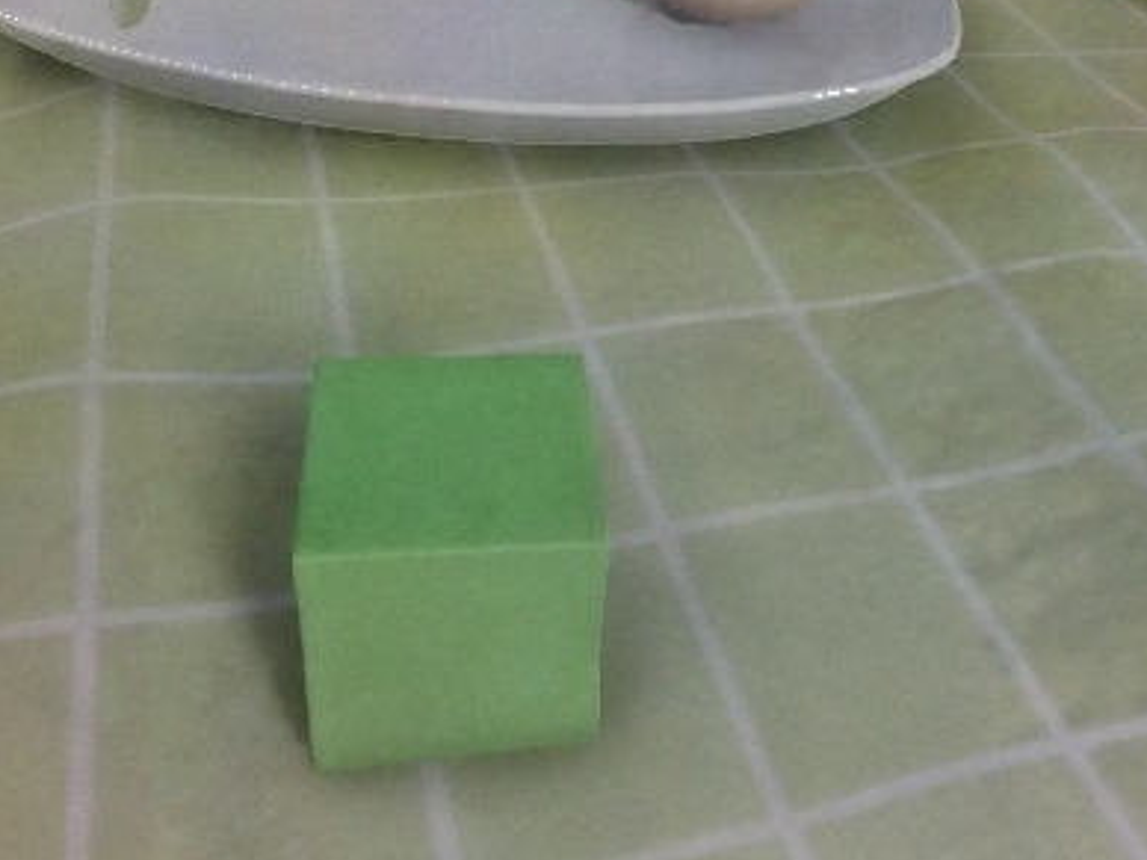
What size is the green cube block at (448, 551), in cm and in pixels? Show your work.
Actual size ≈ 4.8 cm
Opposite edges: (444, 354), (454, 756)
Size in pixels = sqrt((454 - 444)^2 + (756 - 354)^2) = 402 px
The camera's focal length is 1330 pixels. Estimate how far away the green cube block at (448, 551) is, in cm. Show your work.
Depth = focal length * actual size / size in pixels = 1330 * 4.8 / 402 = 15.9 cm
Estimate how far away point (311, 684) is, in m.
0.149
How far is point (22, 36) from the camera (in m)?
0.266
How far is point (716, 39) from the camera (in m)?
0.326
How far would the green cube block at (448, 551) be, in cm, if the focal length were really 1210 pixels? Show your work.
Depth = focal length * actual size / size in pixels = 1210 * 4.8 / 402 = 14.4 cm
